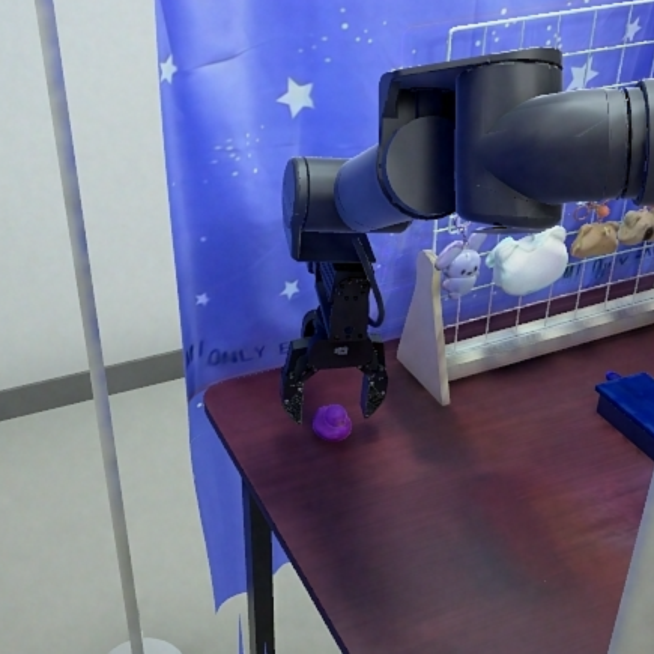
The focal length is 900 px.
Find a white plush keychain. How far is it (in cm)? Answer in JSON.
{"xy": [514, 260], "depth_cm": 113.1}
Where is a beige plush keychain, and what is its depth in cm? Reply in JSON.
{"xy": [642, 220], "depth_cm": 118.8}
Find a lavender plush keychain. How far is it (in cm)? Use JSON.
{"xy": [454, 265], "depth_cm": 111.4}
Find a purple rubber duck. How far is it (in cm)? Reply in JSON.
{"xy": [333, 430], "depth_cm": 111.5}
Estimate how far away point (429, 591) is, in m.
0.916
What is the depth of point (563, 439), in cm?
111.0
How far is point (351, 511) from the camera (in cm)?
101.9
